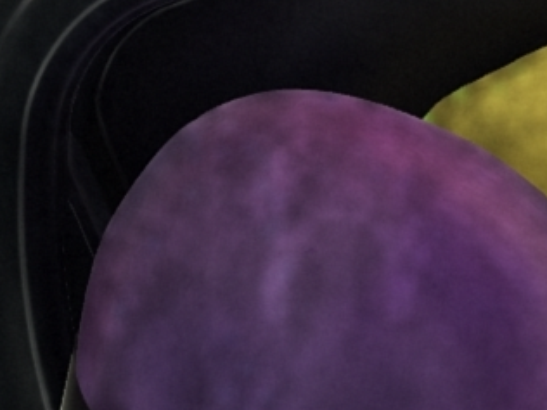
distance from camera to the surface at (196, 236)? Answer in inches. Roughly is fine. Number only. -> 5
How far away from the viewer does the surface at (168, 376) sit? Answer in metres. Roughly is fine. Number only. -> 0.12
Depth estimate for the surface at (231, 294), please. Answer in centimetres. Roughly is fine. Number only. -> 12
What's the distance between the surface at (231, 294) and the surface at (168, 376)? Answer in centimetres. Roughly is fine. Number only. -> 1
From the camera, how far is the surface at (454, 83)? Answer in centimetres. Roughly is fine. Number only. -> 19
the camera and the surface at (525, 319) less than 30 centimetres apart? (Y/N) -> Y
